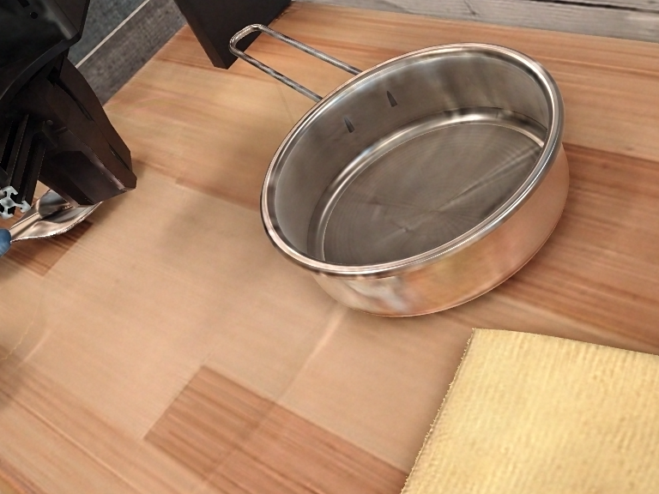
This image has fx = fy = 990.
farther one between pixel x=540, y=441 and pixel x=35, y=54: pixel x=35, y=54
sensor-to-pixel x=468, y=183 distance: 318 mm
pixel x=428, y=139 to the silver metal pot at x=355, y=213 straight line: 37 mm
